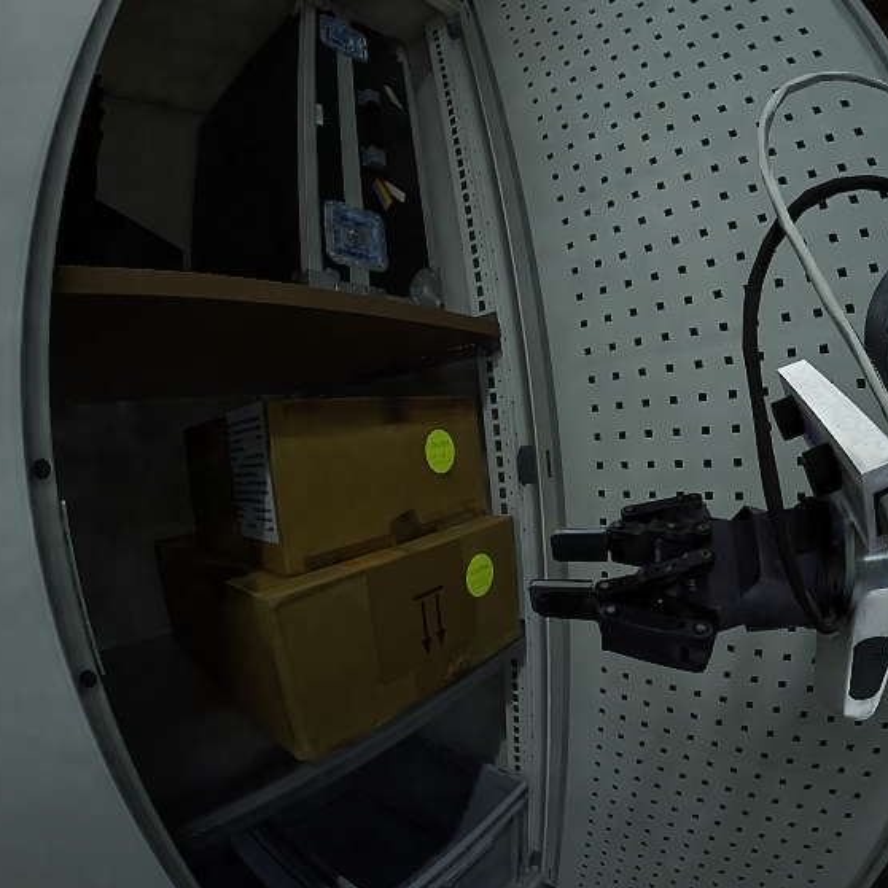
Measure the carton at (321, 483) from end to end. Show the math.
True size ≈ 44.9 cm
Edges: (191, 498), (481, 466)
Apparent size = √((481 − 191)² + (498 − 466)²) = 292 px
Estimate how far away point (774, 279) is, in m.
0.37
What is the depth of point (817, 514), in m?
0.17
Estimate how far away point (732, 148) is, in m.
0.36
